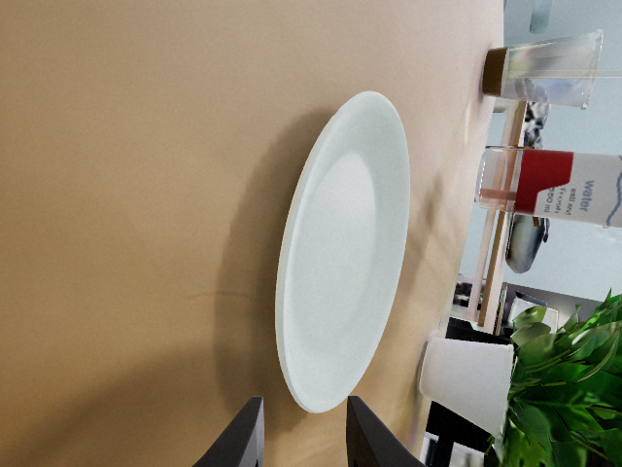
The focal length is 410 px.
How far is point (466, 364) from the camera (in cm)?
45.0
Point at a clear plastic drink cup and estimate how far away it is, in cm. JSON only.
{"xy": [507, 73], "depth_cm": 52.9}
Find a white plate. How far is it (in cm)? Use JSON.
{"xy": [327, 244], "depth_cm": 19.3}
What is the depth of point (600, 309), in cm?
44.6
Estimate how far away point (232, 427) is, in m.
0.086
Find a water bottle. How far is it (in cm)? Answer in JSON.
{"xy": [597, 191], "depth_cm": 34.4}
